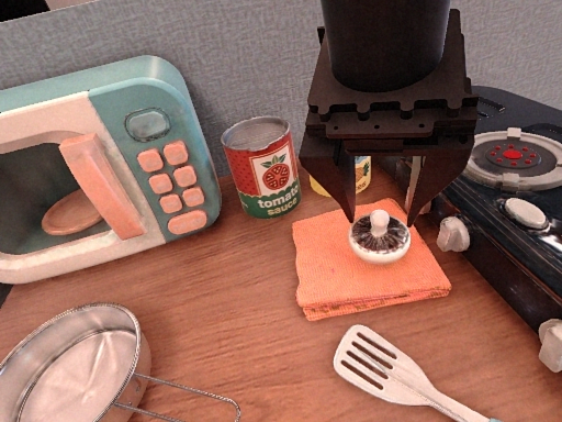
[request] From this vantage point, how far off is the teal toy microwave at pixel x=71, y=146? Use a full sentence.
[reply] The camera depth at the teal toy microwave at pixel x=71, y=146 is 0.233 m.
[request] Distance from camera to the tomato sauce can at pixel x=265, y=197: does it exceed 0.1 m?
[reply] Yes.
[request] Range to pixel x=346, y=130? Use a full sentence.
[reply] The distance from the camera to pixel x=346, y=130 comes out to 0.160 m.
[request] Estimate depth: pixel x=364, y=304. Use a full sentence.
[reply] By my estimate, pixel x=364, y=304 is 0.226 m from the camera.
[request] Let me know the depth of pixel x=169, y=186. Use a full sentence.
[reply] By my estimate, pixel x=169, y=186 is 0.281 m from the camera.
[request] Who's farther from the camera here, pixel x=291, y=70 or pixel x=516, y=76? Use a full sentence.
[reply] When pixel x=291, y=70 and pixel x=516, y=76 are compared by camera distance, the farther is pixel x=516, y=76.
